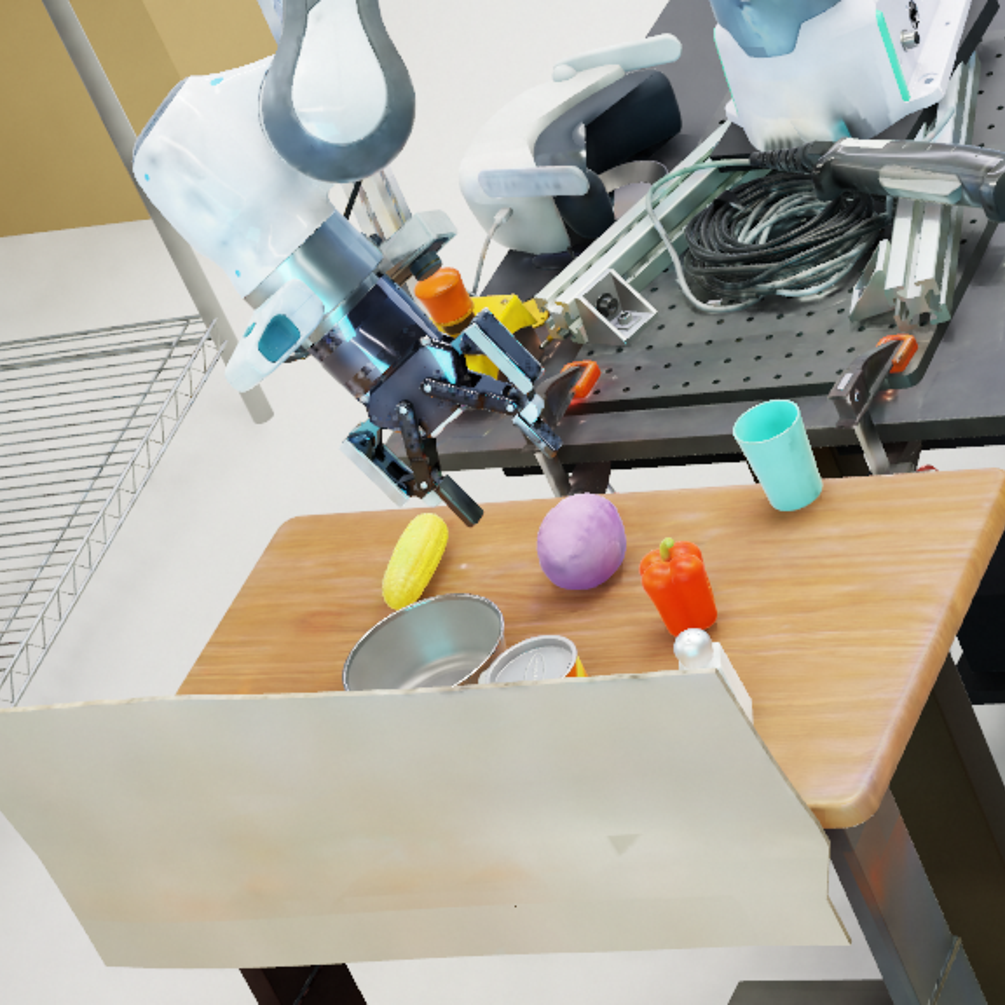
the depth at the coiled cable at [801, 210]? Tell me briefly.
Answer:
3.49 m or so.
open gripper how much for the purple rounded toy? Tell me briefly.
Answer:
Just about 0.06 m.
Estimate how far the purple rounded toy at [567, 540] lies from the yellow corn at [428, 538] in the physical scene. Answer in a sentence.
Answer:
My estimate is 0.15 m.
